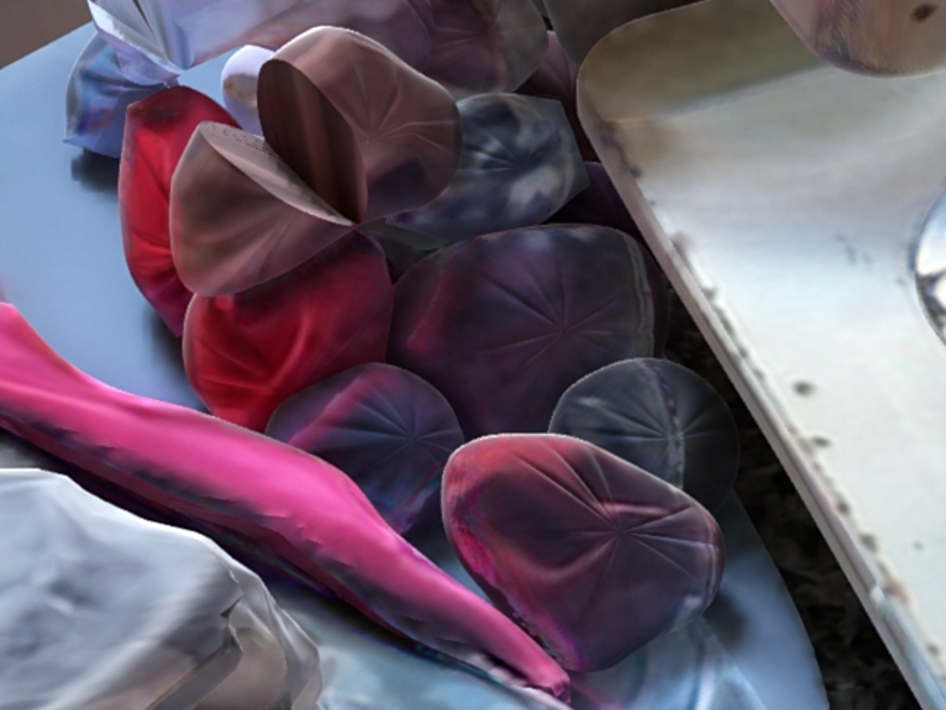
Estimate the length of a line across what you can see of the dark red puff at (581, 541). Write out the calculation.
Physical span ~ 4.3 cm
Opposite edges: (471, 441), (677, 628)
Span in pixels = sqrt((677 - 471)**2 + (628 - 441)**2) = 278 px
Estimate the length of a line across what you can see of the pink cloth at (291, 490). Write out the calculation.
Physical span ~ 1.6 cm
Opposite edges: (264, 543), (310, 454)
Span in pixels = sqrt((310 - 264)**2 + (543 - 454)**2) = 100 px
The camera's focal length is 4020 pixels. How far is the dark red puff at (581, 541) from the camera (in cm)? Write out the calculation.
Distance = focal length * physical span / span in pixels = 4020 * 4.3 / 278 = 62.2 cm
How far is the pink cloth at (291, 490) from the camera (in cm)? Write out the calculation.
Distance = focal length * physical span / span in pixels = 4020 * 1.6 / 100 = 64.3 cm
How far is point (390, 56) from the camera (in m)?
0.645
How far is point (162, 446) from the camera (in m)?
0.630
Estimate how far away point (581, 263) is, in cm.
65.7
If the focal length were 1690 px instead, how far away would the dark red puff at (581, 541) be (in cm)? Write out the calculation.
Distance = focal length * physical span / span in pixels = 1690 * 4.3 / 278 = 26.1 cm
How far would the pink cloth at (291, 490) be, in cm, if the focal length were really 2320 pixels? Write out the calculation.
Distance = focal length * physical span / span in pixels = 2320 * 1.6 / 100 = 37.1 cm
